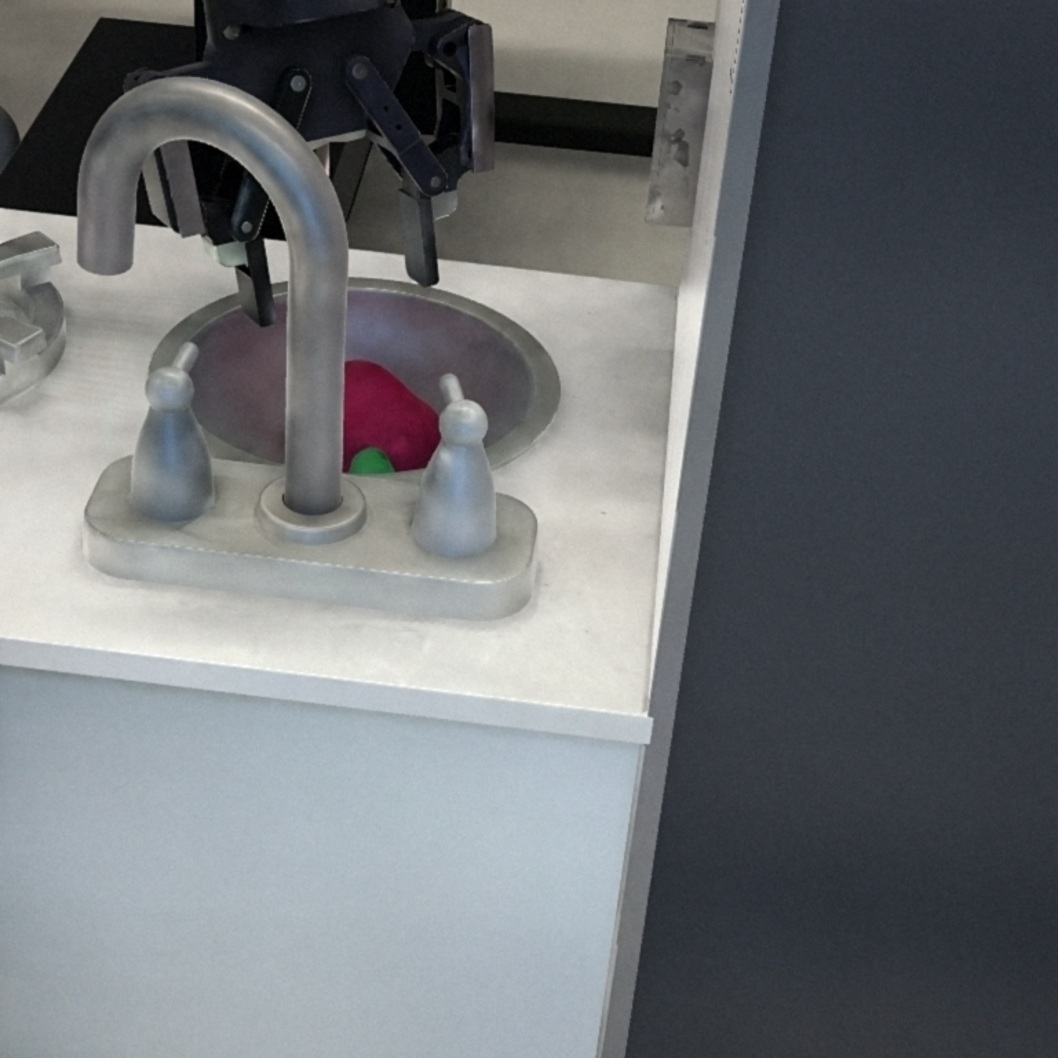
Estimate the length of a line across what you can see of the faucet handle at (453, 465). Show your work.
Real span ≈ 6.4 cm
Opposite edges: (453, 374), (453, 556)
Span in pixels = 556 - 374 = 182 px
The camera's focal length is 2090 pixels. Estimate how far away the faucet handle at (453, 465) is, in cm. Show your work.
Depth = focal length × real span / span in pixels = 2090 × 6.4 / 182 = 73.5 cm
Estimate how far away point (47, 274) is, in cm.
86.3
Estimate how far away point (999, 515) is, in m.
0.642
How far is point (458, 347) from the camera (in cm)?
89.9
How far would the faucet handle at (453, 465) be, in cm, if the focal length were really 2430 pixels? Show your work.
Depth = focal length × real span / span in pixels = 2430 × 6.4 / 182 = 85.5 cm
